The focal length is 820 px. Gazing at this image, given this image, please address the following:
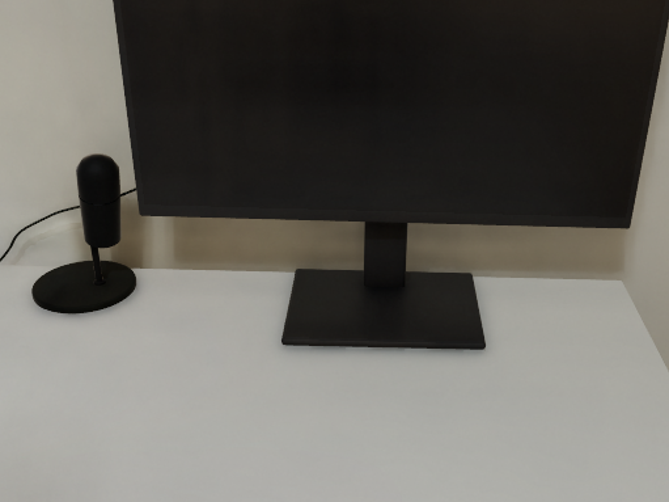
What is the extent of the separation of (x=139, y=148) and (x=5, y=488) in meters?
0.357

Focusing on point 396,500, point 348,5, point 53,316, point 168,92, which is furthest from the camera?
point 53,316

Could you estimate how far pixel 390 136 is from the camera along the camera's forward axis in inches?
33.57

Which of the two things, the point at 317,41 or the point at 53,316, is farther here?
the point at 53,316

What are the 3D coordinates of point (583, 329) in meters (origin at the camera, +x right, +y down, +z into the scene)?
(0.281, 0.089, 0.909)

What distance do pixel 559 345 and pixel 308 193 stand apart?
12.60 inches

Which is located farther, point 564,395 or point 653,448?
point 564,395

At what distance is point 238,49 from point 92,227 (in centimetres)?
26.7

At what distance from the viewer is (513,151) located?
0.852 metres

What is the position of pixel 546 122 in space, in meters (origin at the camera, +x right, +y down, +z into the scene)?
(0.219, -0.133, 0.835)

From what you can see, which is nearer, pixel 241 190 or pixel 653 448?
pixel 653 448

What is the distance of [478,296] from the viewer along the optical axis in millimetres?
975

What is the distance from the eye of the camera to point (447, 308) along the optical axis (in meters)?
0.931

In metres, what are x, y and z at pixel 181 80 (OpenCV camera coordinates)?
(-0.153, -0.171, 0.839)

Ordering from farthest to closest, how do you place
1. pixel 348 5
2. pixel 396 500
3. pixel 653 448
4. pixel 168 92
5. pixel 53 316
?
pixel 53 316, pixel 168 92, pixel 348 5, pixel 653 448, pixel 396 500

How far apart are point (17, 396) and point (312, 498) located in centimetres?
32.0

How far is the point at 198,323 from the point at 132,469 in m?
0.236

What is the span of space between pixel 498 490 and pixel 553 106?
1.273ft

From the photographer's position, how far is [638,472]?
0.703 m

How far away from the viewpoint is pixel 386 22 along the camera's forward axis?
800 millimetres

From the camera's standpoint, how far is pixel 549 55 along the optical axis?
0.804 meters

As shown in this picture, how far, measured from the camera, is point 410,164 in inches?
34.07

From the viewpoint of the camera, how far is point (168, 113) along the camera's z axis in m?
0.856
